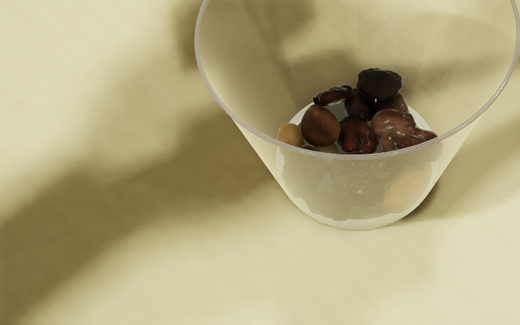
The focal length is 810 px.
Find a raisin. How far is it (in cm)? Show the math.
Pixel: (374, 76)
Edge pixels: (357, 81), (402, 85)
Size in pixels = √((402 − 357)² + (85 − 81)²) = 45 px
Actual size ≈ 1.5 cm
Distance = focal length × actual size / size in pixels = 810 × 1.5 / 45 = 27.0 cm
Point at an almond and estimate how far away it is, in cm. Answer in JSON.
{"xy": [317, 119], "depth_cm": 27.3}
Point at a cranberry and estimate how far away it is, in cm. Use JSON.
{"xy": [354, 131], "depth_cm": 27.2}
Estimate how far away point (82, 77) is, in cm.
31.2
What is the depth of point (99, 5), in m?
0.333
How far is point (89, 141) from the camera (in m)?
0.294
